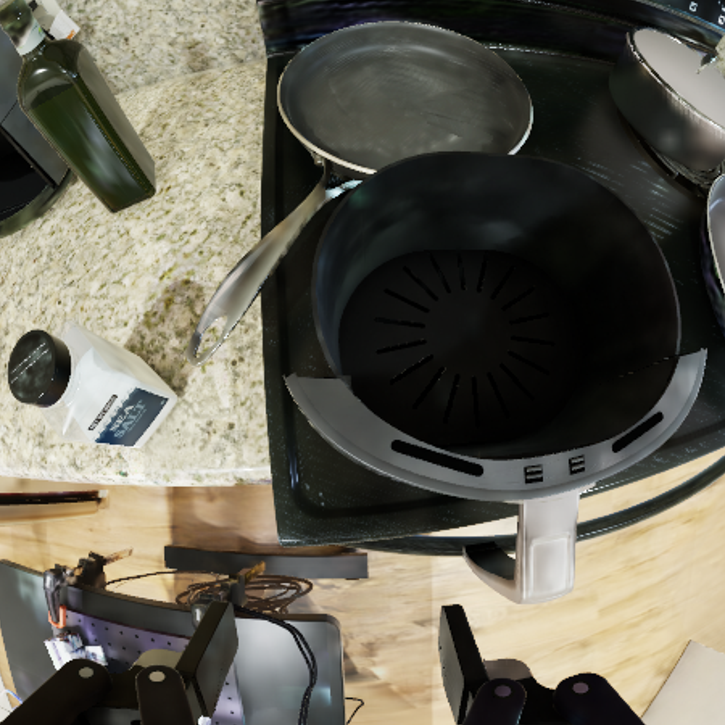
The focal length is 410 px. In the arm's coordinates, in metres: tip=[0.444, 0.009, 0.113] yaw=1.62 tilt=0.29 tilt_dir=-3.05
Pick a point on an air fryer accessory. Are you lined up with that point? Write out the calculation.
Air fryer accessory: pixel (479, 335)
Going straight down, the gripper lands at: (352, 529)
Error right in the picture ≈ 0.099 m
Error up in the picture ≈ 0.148 m
Picture right, in the arm's axes = (cos(yaw), sin(yaw)) = (cos(1.62), sin(1.62)) = (-0.049, 0.999)
Picture up, in the arm's axes = (-sin(yaw), cos(yaw)) = (-0.999, -0.049)
Move = error right * picture right + error up * picture up = 0.099 * (-0.049, 0.999) + 0.148 * (-0.999, -0.049) = (-0.153, 0.092) m
New position = tip + move = (0.444, 0.009) + (-0.153, 0.092) = (0.291, 0.101) m
Length of the move = sqrt((-0.153)^2 + 0.092^2) = 0.179 m
Lined up (within 0.02 m)? 0.179 >= 0.02, so no
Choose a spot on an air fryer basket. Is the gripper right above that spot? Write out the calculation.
Air fryer basket: pixel (522, 218)
Going straight down, the gripper lands at: (352, 529)
Error right in the picture ≈ 0.129 m
Error up in the picture ≈ 0.225 m
Picture right, in the arm's axes = (cos(yaw), sin(yaw)) = (cos(1.62), sin(1.62)) = (-0.049, 0.999)
Picture up, in the arm's axes = (-sin(yaw), cos(yaw)) = (-0.999, -0.049)
Move = error right * picture right + error up * picture up = 0.129 * (-0.049, 0.999) + 0.225 * (-0.999, -0.049) = (-0.231, 0.118) m
New position = tip + move = (0.444, 0.009) + (-0.231, 0.118) = (0.213, 0.127) m
Length of the move = sqrt((-0.231)^2 + 0.118^2) = 0.259 m
Lined up (within 0.02 m)? 0.259 >= 0.02, so no
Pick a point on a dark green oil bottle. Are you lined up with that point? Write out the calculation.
Dark green oil bottle: pixel (86, 107)
Going straight down, the gripper lands at: (352, 529)
Error right in the picture ≈ -0.261 m
Error up in the picture ≈ 0.357 m
Picture right, in the arm's axes = (cos(yaw), sin(yaw)) = (cos(1.62), sin(1.62)) = (-0.049, 0.999)
Picture up, in the arm's axes = (-sin(yaw), cos(yaw)) = (-0.999, -0.049)
Move = error right * picture right + error up * picture up = -0.261 * (-0.049, 0.999) + 0.357 * (-0.999, -0.049) = (-0.344, -0.278) m
New position = tip + move = (0.444, 0.009) + (-0.344, -0.278) = (0.100, -0.269) m
Length of the move = sqrt((-0.344)^2 + (-0.278)^2) = 0.442 m
Lined up (within 0.02 m)? 0.442 >= 0.02, so no
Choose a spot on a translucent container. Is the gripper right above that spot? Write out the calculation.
Translucent container: pixel (121, 382)
Going straight down, the gripper lands at: (352, 529)
Error right in the picture ≈ -0.178 m
Error up in the picture ≈ 0.104 m
Picture right, in the arm's axes = (cos(yaw), sin(yaw)) = (cos(1.62), sin(1.62)) = (-0.049, 0.999)
Picture up, in the arm's axes = (-sin(yaw), cos(yaw)) = (-0.999, -0.049)
Move = error right * picture right + error up * picture up = -0.178 * (-0.049, 0.999) + 0.104 * (-0.999, -0.049) = (-0.095, -0.183) m
New position = tip + move = (0.444, 0.009) + (-0.095, -0.183) = (0.349, -0.174) m
Length of the move = sqrt((-0.095)^2 + (-0.183)^2) = 0.206 m
Lined up (within 0.02 m)? 0.206 >= 0.02, so no
